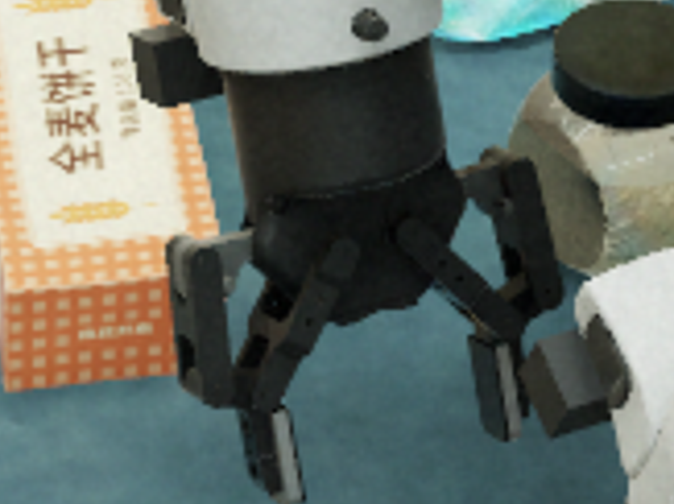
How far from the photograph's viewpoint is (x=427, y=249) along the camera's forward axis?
5.834ft

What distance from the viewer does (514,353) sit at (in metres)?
1.814

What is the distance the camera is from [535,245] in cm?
180.3

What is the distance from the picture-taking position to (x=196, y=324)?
1756 millimetres

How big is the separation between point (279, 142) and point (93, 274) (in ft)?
0.712

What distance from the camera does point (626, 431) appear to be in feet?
5.078

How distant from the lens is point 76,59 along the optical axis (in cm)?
204.4

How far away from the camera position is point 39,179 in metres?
1.987

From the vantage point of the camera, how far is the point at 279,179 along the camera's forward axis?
1.750 metres

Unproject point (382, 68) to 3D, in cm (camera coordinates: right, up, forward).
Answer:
(1.6, 6.4, 173.6)

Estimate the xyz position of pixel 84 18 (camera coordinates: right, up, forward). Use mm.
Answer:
(-104, 97, 2066)

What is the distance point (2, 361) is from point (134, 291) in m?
0.065

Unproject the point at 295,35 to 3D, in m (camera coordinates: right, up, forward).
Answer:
(-0.014, 0.075, 1.721)

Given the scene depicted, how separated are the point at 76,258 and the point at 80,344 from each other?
1.38 inches

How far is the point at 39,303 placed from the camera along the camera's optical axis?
6.365 feet
